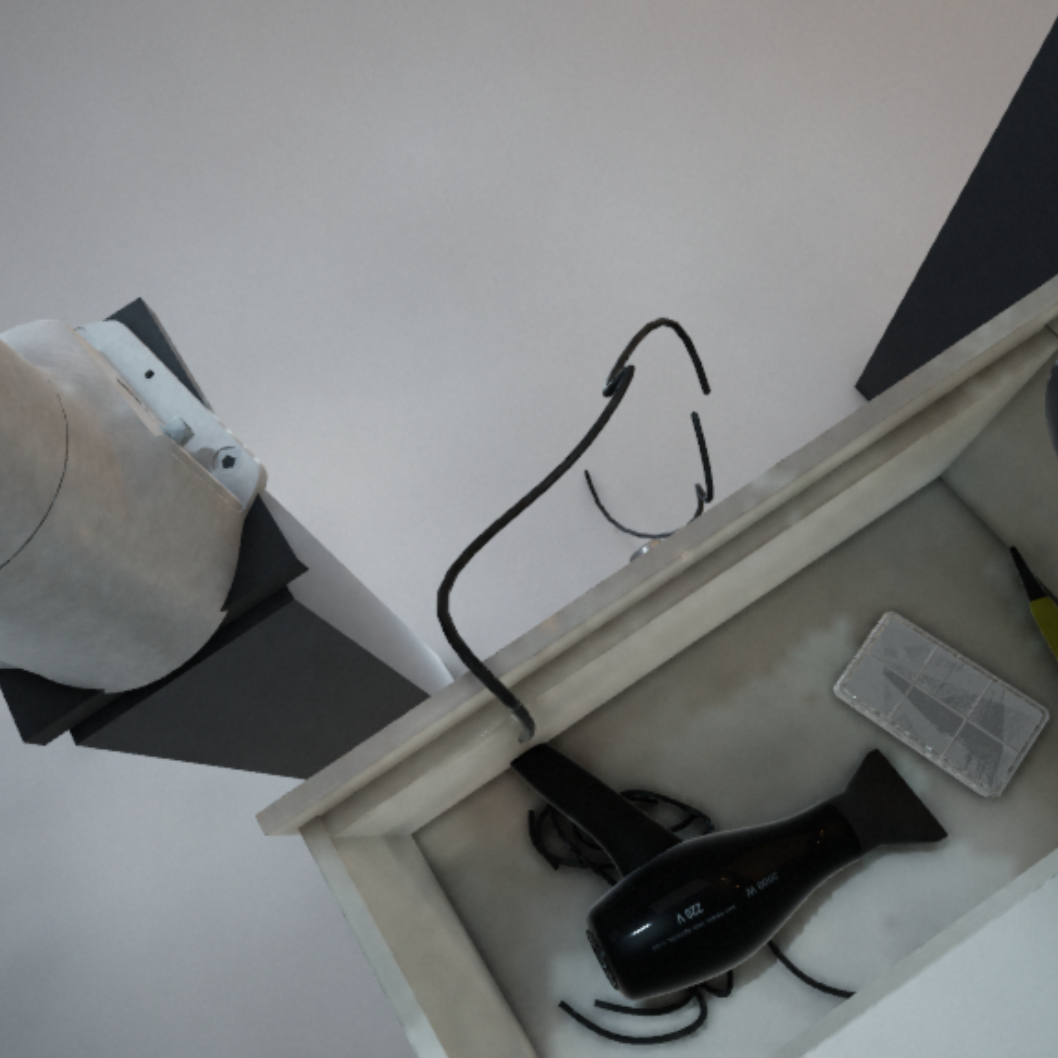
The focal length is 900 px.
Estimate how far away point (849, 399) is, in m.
1.379
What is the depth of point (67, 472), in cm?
35.3
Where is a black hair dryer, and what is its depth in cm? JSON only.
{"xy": [691, 917], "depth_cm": 57.8}
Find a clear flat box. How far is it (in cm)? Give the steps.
Position in the image: (897, 691)
Endpoints: (912, 747), (970, 661)
Span in the image = √((970 − 912)² + (747 − 661)²) = 104 px
Real span ≈ 7.7 cm
Distance = focal length × real span ÷ span in the image = 900 × 7.7 ÷ 104 = 66.6 cm
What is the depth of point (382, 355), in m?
1.548
